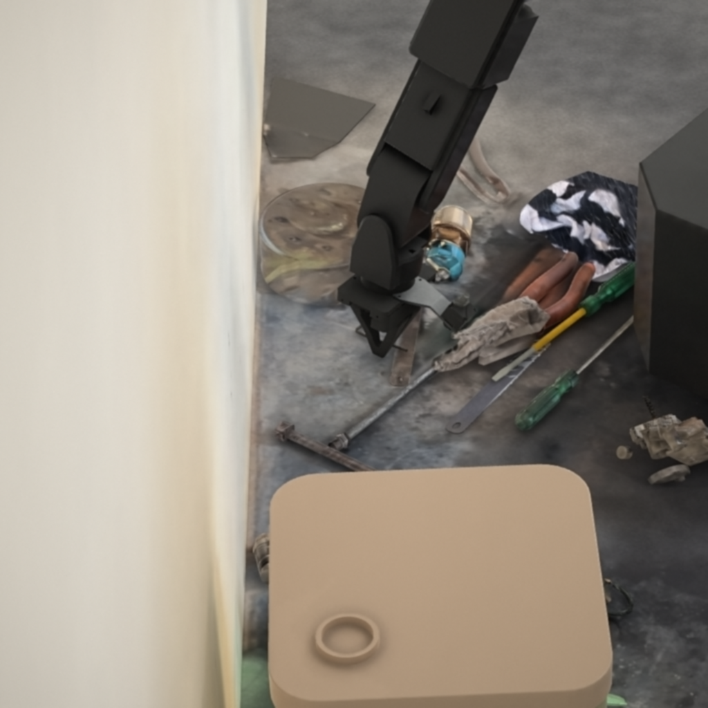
Query: How far does the camera sit from the flat dark grey sheet located at (x=299, y=121)? Give it in metres.
Result: The flat dark grey sheet located at (x=299, y=121) sits about 3.18 meters away.
Query: Which is the more faraway one, the green screwdriver located at (x=613, y=284) or point (x=404, y=599)?
Result: The green screwdriver located at (x=613, y=284) is more distant.
Query: Tell me if point (x=415, y=317) is beyond 2 meters from the camera.
Result: Yes
Query: Check whether the distance from the camera to point (x=581, y=241) exceeds 6 meters.
Result: No
Query: Where along the depth axis is point (x=481, y=8), counting from the camera? Give it in metres.
Result: About 2.53 meters from the camera.
